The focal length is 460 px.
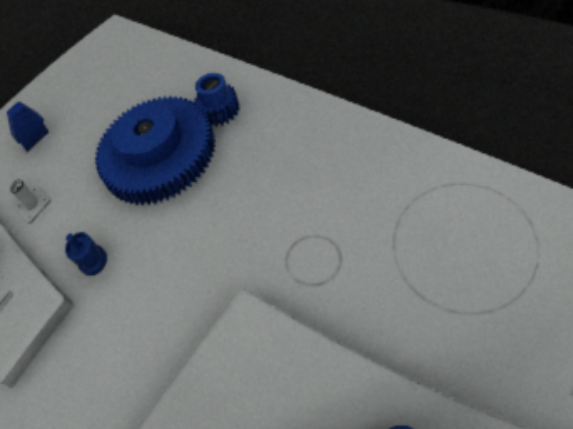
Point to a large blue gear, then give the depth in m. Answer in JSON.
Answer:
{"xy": [176, 166], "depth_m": 0.208}

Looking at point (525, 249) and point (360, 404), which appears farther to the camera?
point (525, 249)

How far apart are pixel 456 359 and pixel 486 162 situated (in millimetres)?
93

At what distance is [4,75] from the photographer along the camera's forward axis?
0.312 m

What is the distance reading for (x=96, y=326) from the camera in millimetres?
182

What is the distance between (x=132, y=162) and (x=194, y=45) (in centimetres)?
10.5

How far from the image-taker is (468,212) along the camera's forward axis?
18.3 cm

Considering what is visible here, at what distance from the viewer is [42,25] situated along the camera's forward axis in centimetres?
34.5

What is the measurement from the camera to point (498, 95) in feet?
0.740

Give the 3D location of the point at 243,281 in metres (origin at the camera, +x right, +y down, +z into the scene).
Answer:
(-0.018, 0.027, 0.184)

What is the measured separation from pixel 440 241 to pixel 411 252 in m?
0.013

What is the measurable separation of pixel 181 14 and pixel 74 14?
4.53 inches

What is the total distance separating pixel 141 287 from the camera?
0.619ft

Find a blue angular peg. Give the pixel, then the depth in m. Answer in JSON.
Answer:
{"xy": [29, 129], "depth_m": 0.237}

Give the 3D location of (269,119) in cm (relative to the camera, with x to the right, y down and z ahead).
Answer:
(-0.9, -4.8, 22.9)

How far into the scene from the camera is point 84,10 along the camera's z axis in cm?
34.5

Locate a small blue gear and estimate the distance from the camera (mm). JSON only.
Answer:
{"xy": [228, 104], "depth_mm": 224}

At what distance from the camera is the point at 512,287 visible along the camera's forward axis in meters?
0.162

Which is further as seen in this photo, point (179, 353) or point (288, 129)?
point (288, 129)

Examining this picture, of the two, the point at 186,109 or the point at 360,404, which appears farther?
the point at 186,109
